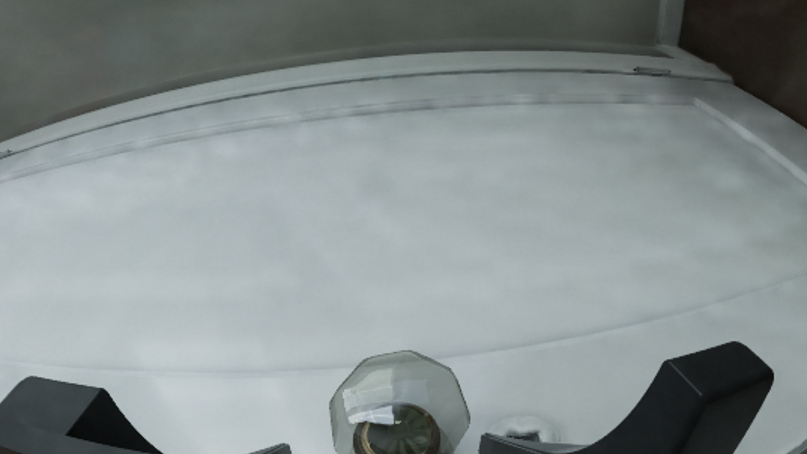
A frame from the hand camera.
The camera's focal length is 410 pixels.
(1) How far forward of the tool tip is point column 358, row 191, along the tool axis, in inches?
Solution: 12.0in
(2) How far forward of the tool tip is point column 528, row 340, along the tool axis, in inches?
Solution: 4.0in
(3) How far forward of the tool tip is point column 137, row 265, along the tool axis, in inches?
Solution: 8.6in
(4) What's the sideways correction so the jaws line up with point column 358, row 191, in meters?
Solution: left 0.015m
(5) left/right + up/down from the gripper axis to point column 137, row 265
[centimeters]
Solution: left 23.0cm, down 2.5cm
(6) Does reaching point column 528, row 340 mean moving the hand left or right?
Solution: right
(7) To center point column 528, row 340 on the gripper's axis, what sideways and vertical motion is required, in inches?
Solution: right 3.9in, down 0.9in
